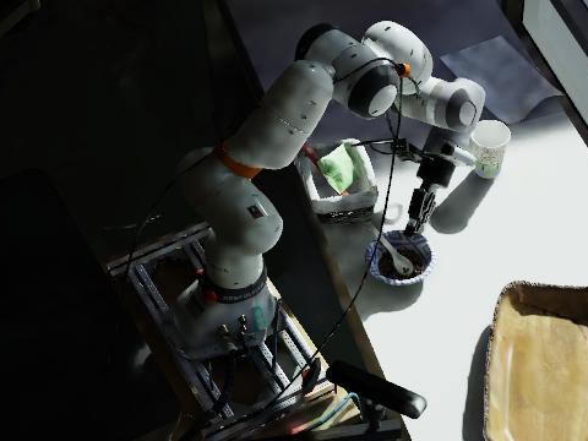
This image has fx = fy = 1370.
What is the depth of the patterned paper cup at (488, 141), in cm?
311.8
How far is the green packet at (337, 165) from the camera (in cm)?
303.6
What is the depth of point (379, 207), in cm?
303.0
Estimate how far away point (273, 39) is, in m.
3.408
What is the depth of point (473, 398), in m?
2.691
